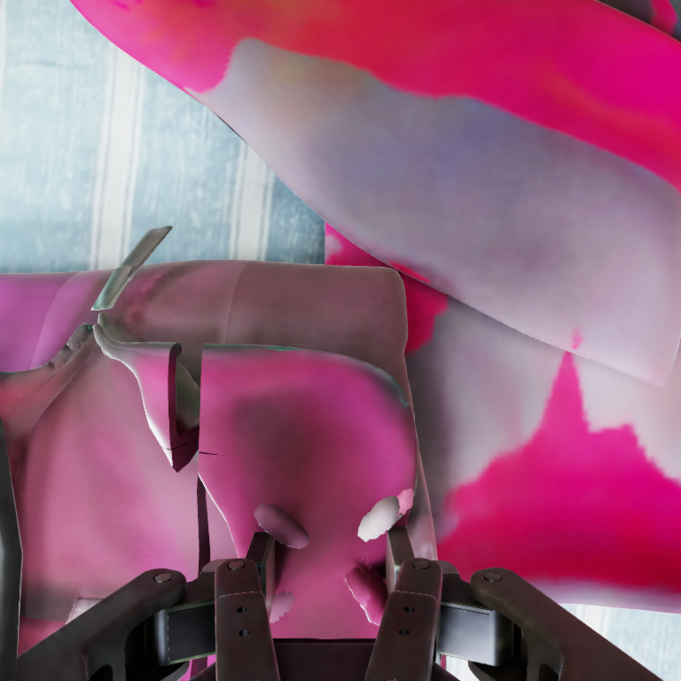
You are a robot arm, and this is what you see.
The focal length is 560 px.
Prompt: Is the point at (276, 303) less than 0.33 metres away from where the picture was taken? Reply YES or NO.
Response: YES

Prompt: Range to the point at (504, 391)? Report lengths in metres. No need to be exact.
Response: 0.28 metres

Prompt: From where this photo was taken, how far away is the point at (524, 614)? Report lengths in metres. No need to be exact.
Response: 0.13 metres

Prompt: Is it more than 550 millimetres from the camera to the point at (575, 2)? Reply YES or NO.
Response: NO

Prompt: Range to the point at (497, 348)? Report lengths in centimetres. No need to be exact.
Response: 28 centimetres

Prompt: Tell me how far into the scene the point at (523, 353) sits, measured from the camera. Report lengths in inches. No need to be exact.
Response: 11 inches

